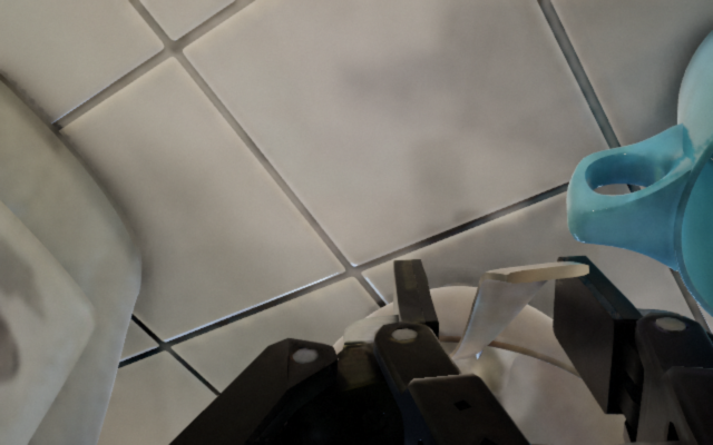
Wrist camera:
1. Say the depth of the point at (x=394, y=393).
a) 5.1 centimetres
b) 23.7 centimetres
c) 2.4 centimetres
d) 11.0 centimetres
d
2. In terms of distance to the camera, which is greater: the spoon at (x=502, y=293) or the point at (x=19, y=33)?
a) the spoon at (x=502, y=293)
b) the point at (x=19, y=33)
b
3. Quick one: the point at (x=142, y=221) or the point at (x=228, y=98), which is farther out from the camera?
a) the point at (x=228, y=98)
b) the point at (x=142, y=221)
b
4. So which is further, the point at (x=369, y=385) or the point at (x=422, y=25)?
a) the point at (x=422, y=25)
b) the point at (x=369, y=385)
a
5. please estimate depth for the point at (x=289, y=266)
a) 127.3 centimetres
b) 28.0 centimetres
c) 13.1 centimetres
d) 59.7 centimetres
b
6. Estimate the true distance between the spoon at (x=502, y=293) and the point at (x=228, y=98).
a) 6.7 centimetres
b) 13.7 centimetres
b
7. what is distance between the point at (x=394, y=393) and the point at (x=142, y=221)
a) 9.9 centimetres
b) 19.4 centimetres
b
